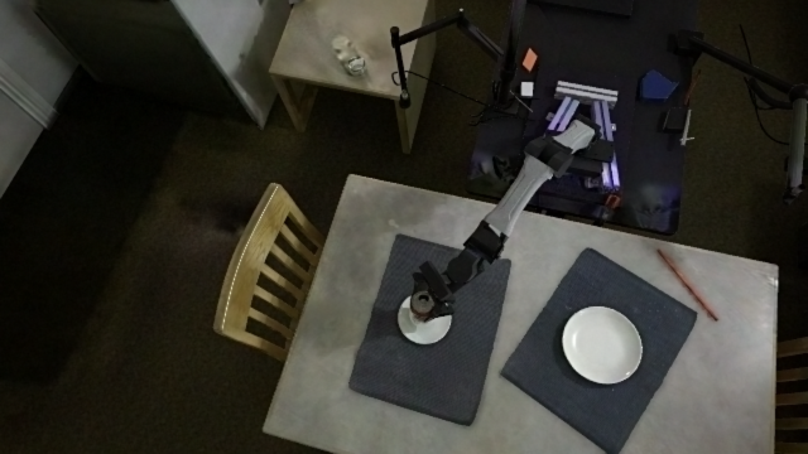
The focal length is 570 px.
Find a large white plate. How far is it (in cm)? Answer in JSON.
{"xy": [591, 338], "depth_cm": 146.4}
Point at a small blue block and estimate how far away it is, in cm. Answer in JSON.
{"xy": [655, 82], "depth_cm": 176.6}
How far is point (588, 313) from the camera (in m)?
1.48
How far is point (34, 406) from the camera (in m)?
2.22
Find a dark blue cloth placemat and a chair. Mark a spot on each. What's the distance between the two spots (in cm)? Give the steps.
Dark blue cloth placemat: at (604, 420), depth ≈ 139.0 cm
Chair: at (234, 284), depth ≈ 144.0 cm
Gap in the image plane ≈ 97.1 cm
Depth gap = 144.0 - 139.0 = 5.0 cm
Total distance = √(gap in the image plane² + depth gap²) = √(97.1² + 5.0²) = 97.2 cm
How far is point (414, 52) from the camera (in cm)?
225.2
